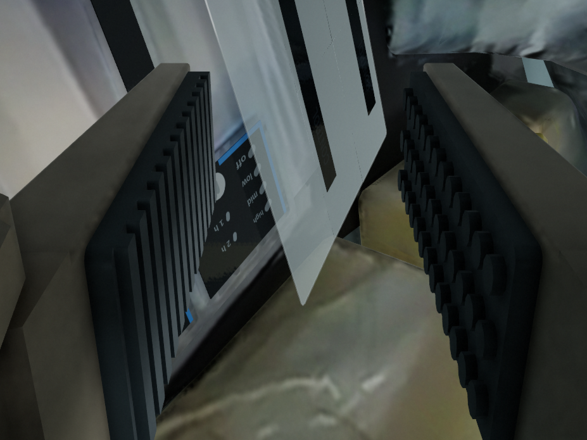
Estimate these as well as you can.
[INFO] farther one between the point at 503,130 and the clear striped sheet at pixel 282,117: The clear striped sheet at pixel 282,117.
[INFO] distance from camera to the point at 464,111: 7.9 cm.
[INFO] the point at 79,284-the point at 349,230 closer to camera: The point at 79,284.
[INFO] deeper object, the point at 4,74 vs the point at 252,161: The point at 252,161.
